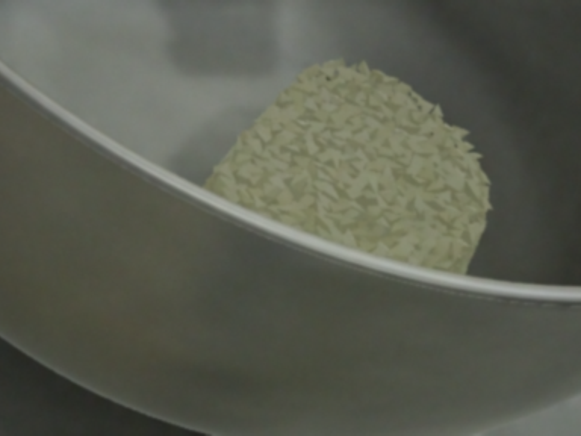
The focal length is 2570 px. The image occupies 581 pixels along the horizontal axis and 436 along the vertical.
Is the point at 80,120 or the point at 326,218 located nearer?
the point at 80,120

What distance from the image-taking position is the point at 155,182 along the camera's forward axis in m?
0.38

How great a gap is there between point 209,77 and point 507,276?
0.253 ft

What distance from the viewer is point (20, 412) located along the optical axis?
0.48 metres

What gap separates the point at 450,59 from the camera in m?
0.56

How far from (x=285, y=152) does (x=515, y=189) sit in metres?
0.07

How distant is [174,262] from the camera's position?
15.65 inches

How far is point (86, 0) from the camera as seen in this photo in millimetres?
547

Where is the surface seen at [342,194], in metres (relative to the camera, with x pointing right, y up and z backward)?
(0.010, 0.004, -0.483)

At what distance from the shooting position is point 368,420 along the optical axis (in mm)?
431

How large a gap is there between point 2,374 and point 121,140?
63 millimetres

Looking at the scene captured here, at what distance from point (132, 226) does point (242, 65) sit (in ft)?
0.54

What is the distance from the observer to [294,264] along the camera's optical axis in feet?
1.28

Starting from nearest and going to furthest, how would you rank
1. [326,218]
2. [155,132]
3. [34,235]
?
[34,235], [326,218], [155,132]

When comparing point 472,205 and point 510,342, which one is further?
point 472,205

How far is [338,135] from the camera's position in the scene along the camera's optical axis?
49.5 cm

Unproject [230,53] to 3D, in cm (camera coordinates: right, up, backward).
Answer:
(-1.3, 3.5, -55.5)

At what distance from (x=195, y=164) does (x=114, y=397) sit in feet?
0.30

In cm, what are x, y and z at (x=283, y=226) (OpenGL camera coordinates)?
(-0.1, -0.1, -38.3)

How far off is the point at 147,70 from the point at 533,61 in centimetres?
8.5

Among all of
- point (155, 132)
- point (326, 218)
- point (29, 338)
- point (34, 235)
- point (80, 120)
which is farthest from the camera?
point (155, 132)

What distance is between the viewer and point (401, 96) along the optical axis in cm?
51.1

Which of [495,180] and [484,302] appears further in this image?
[495,180]
